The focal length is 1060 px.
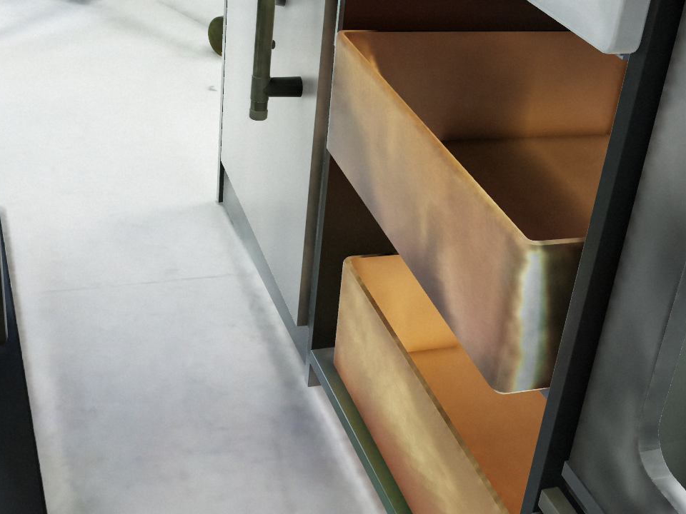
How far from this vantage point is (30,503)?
2.224 feet

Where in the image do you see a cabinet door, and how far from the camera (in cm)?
[276,168], 90.1 cm

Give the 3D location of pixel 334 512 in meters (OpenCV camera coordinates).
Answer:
(-0.006, 0.185, 0.766)

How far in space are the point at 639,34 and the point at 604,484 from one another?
209 millimetres

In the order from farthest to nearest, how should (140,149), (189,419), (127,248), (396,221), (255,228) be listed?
(140,149) > (127,248) > (255,228) > (189,419) > (396,221)

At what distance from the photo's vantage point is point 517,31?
29.84 inches

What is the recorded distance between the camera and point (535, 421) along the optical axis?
0.805 m

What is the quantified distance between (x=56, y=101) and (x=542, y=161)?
79.5 cm

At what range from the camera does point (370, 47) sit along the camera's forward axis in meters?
0.728

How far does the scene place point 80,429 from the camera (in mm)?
819

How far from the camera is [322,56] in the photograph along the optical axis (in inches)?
29.84

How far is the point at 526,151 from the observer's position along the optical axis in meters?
0.781

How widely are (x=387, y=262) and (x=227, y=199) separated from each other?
14.34 inches

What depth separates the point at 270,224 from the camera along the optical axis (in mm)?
938

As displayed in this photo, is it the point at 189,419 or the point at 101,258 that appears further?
the point at 101,258

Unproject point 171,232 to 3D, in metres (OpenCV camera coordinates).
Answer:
(-0.177, -0.025, 1.099)

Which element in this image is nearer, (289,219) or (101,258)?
(289,219)

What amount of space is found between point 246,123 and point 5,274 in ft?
0.850
